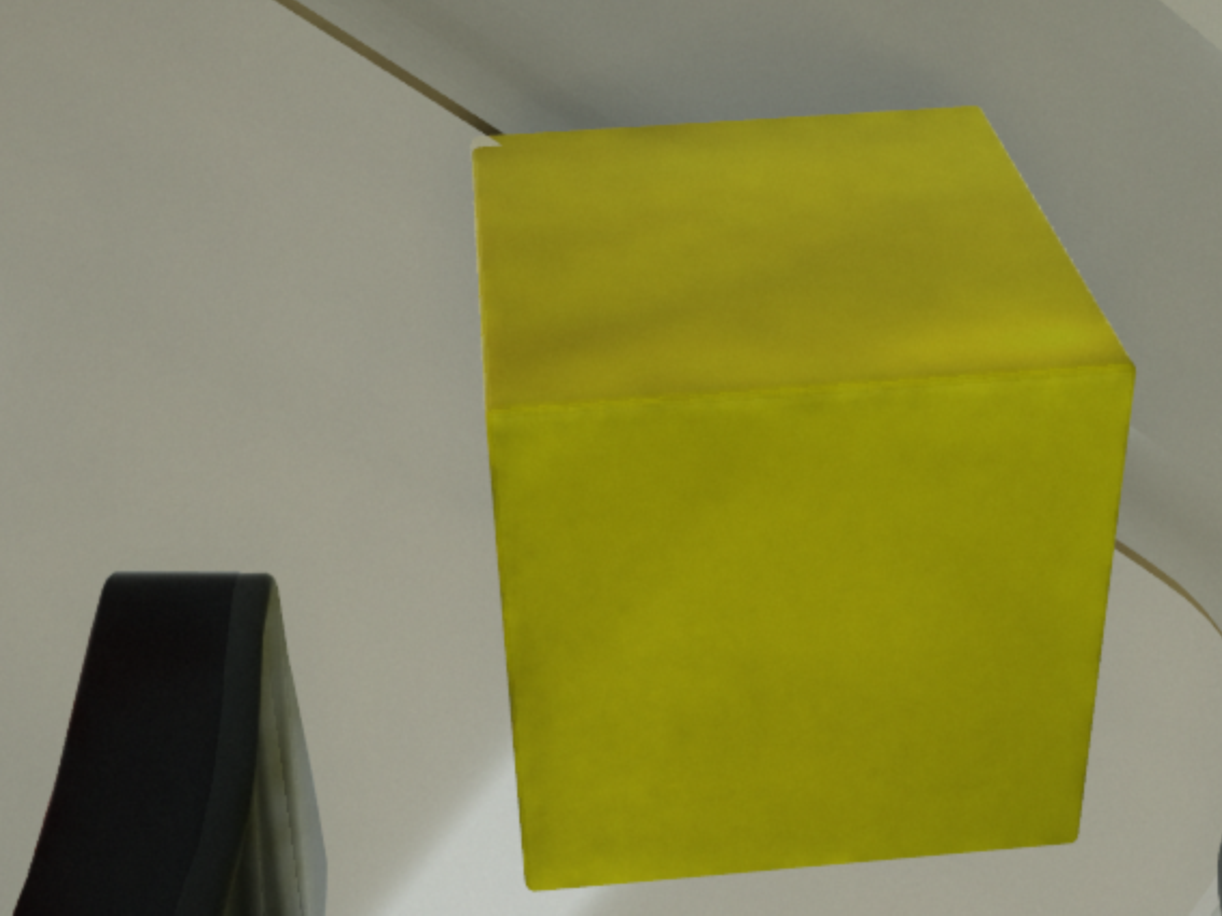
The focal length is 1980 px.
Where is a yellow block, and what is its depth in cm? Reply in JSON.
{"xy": [798, 552], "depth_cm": 7.8}
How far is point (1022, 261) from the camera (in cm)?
8.2
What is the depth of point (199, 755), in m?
0.073
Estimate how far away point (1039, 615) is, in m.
0.081
